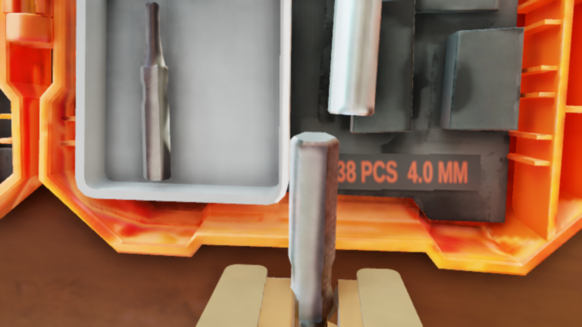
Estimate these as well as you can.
The spot at pixel (55, 211) is at a depth of 11.5 centimeters.
The range from the camera to the silver extension bar at (349, 57) is 8.4 centimeters.
From the viewpoint of this photo, the spot at pixel (229, 185) is 10.0 centimeters away.
The spot at pixel (245, 228) lies at roughly 9.7 centimeters from the camera.
In camera coordinates, the spot at pixel (368, 203) has a depth of 11.0 centimeters.
The camera sees the spot at pixel (486, 52) at a depth of 9.5 centimeters.
Measured point to point, the spot at pixel (229, 185) and the silver extension bar at (349, 57) are 3.1 centimeters apart.
Measured point to point, the spot at pixel (368, 203) and the spot at pixel (245, 228) are 2.5 centimeters apart.
